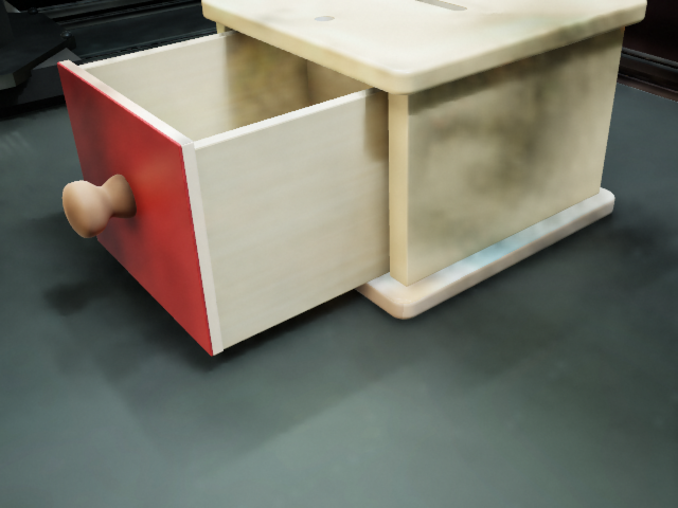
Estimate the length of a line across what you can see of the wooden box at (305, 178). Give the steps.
Actual span ≈ 24.6 cm
Edges: (83, 178), (601, 178)
Apparent span = 601 − 83 = 518 px
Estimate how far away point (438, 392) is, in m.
0.291
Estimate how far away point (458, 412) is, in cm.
28.1
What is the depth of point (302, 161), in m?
0.283
